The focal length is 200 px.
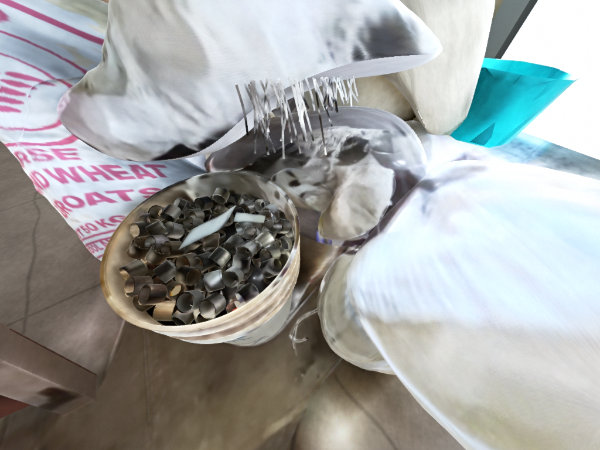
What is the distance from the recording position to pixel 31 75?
26.7 centimetres

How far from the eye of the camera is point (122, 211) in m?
0.386

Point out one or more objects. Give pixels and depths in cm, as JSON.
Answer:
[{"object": "dark steel bushing", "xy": [166, 268], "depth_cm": 27.4}]

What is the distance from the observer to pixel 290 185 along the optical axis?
0.403m

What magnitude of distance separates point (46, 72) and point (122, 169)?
0.148m

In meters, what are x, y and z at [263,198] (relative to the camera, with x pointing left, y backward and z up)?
(0.078, -0.424, 0.058)

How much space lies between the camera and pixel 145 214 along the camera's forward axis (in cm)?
34.1

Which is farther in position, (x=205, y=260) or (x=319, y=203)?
(x=319, y=203)

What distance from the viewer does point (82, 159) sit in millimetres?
332

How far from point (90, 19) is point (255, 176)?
0.357m

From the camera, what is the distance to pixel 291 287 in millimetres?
352

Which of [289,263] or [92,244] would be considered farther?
[92,244]

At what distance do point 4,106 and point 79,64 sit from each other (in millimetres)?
113

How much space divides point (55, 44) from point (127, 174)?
192 millimetres

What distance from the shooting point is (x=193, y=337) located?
275 mm

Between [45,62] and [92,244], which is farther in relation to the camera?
[92,244]

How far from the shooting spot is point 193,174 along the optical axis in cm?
49.5

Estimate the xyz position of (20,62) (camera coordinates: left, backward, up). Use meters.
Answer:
(0.371, -0.259, 0.215)
